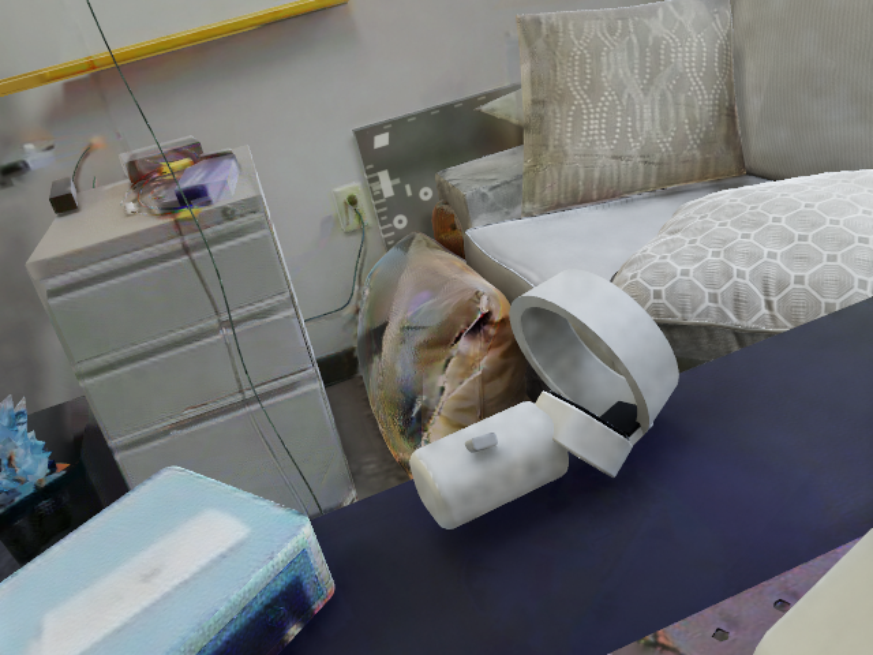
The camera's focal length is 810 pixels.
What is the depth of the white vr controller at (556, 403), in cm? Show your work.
Actual span ≈ 12.0 cm
Opposite edges: (483, 514), (628, 295)
Span in the image = √((628 − 483)² + (514 − 295)²) = 263 px
Depth = focal length × actual span / span in the image = 810 × 12.0 / 263 = 37.0 cm
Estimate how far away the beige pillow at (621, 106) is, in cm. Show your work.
Actual span ≈ 42.9 cm
Opposite edges: (524, 116), (734, 95)
Span in the image = √((734 − 524)² + (116 − 95)²) = 211 px
Depth = focal length × actual span / span in the image = 810 × 42.9 / 211 = 164.7 cm
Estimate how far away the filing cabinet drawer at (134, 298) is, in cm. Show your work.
Actual span ≈ 15.4 cm
Opposite edges: (120, 253), (147, 339)
Span in the image = √((147 − 120)² + (339 − 253)²) = 90 px
Depth = focal length × actual span / span in the image = 810 × 15.4 / 90 = 138.6 cm
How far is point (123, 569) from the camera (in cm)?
34.4
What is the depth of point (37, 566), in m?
0.361
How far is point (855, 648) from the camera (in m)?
0.150
